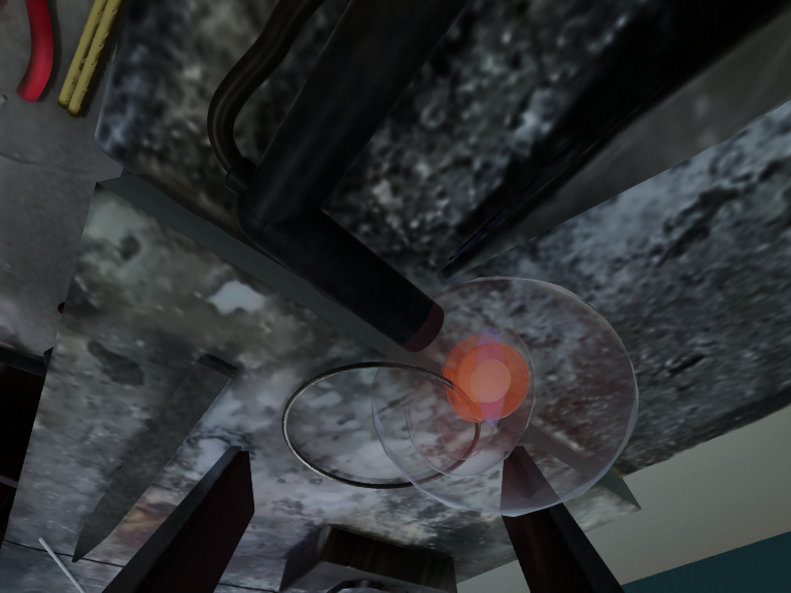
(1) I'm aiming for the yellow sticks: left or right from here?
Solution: left
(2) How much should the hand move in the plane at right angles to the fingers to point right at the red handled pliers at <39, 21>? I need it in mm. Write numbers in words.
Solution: left two hundred thirty-two millimetres / up two hundred twenty-one millimetres
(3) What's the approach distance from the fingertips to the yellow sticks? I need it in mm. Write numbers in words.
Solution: one hundred fifty millimetres
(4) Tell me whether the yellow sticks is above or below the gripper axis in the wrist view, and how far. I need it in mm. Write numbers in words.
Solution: up two hundred thirteen millimetres
